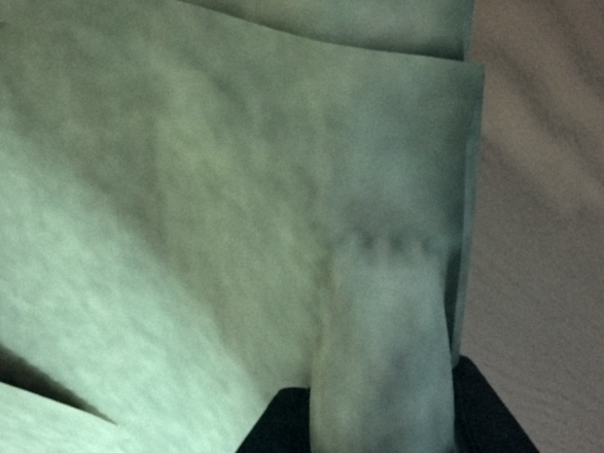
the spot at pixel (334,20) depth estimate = 8.9 cm.
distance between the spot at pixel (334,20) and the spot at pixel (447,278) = 2.9 cm.
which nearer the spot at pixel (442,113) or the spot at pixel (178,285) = The spot at pixel (442,113).
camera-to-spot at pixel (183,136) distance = 10.0 cm.
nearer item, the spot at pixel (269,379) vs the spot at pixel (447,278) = The spot at pixel (447,278).
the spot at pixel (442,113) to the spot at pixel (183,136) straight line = 3.3 cm.
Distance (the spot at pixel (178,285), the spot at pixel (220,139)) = 2.6 cm.
